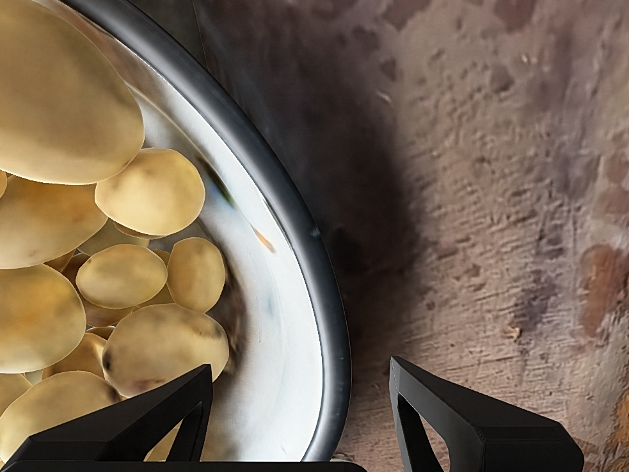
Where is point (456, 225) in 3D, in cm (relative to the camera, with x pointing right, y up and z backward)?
(8.2, 0.6, -25.3)

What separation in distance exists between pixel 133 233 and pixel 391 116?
175 millimetres

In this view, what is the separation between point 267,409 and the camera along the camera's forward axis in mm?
330

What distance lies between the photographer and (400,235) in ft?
0.866

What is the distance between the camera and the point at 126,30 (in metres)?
0.185

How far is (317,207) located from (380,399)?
0.158 meters

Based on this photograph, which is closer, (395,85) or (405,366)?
(405,366)

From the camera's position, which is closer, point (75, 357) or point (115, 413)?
point (115, 413)

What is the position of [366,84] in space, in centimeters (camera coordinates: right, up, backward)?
(2.7, 8.0, -23.0)

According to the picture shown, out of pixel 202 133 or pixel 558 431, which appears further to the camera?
pixel 202 133

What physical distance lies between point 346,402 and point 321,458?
0.055 metres

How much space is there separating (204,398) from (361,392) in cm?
19.9

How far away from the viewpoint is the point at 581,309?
0.851 ft

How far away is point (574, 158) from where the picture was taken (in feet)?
0.730

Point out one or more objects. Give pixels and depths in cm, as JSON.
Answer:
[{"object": "peeled potato", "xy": [157, 183], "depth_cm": 21.8}]

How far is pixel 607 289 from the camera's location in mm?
252

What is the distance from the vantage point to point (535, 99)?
0.704 ft

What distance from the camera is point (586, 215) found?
234mm
